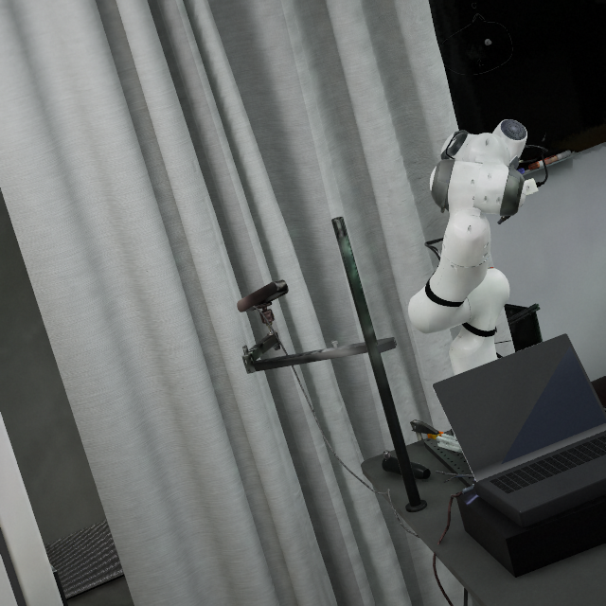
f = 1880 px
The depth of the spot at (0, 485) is 3.34 meters.
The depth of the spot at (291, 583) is 4.92 meters.
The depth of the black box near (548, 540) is 3.90 meters.
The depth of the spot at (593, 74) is 6.43 meters.
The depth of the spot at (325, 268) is 4.87 meters.
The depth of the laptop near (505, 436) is 4.12 meters.
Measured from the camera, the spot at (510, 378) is 4.17 meters away.
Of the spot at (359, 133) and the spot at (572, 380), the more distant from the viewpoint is the spot at (359, 133).
